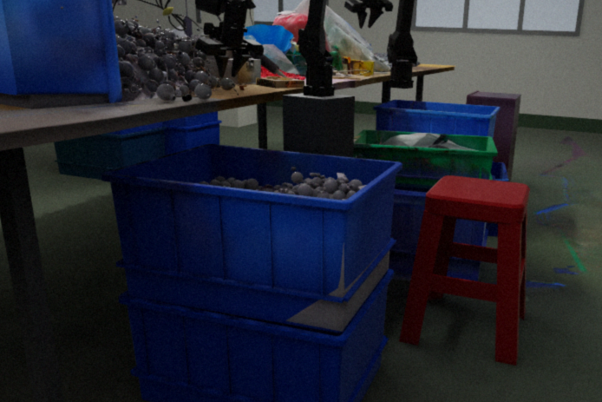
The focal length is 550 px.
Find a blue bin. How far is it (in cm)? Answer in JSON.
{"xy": [230, 259], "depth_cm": 115.7}
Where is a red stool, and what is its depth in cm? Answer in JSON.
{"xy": [439, 201], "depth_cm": 154.2}
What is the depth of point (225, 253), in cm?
115.6
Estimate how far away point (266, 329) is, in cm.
116.0
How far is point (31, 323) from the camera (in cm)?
113.6
